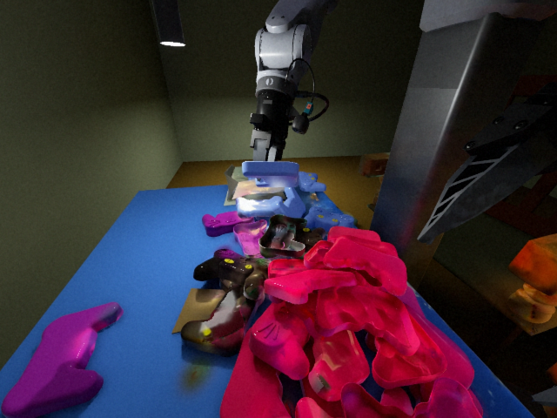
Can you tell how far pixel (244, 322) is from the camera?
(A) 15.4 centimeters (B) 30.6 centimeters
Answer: B
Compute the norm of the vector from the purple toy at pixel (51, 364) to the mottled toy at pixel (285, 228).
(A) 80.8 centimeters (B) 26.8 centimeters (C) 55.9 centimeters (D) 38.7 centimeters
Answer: D
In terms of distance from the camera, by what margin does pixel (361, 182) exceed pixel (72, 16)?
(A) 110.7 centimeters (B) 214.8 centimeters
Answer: A
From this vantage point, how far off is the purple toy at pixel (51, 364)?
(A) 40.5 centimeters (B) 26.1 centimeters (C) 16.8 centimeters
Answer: B
